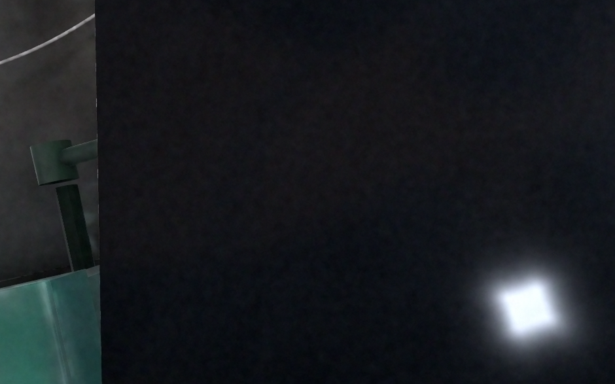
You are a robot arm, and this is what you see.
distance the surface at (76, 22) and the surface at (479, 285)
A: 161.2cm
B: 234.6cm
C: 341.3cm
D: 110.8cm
D
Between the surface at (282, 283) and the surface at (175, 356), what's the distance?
1.8cm
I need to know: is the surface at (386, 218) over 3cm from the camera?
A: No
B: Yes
B
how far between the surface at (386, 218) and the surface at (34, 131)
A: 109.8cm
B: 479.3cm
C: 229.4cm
A
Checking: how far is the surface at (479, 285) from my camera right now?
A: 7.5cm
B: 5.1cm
A
